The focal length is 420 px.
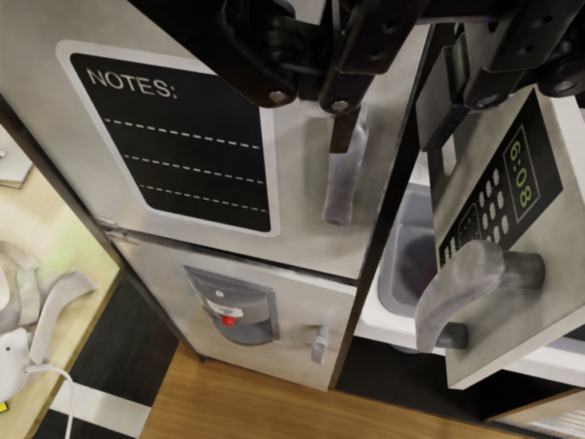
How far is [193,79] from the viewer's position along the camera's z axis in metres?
0.24

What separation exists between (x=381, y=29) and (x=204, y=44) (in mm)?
38

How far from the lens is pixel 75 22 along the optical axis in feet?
0.75

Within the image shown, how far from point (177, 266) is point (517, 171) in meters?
0.39

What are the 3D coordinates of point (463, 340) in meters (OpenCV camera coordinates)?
(0.086, 0.061, 0.212)

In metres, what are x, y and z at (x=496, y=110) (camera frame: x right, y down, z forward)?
(0.095, -0.051, 0.197)

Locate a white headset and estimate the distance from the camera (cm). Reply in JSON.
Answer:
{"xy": [16, 370], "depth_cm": 55.7}

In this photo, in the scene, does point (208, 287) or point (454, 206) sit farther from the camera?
point (208, 287)

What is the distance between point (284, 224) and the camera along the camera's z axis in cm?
35.2

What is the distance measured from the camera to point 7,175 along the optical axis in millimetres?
792

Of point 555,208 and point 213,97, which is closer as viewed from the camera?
point 555,208

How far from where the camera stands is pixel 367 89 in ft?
0.37

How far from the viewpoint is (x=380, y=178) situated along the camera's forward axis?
273mm

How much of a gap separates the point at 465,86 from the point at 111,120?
0.806ft

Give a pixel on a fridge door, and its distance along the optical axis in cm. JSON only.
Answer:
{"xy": [287, 344], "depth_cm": 63.4}

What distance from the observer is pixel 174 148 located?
0.30 meters

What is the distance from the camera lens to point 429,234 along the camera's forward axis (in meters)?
0.61

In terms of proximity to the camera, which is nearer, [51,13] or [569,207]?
[569,207]

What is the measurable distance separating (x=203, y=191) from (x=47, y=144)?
0.13 m
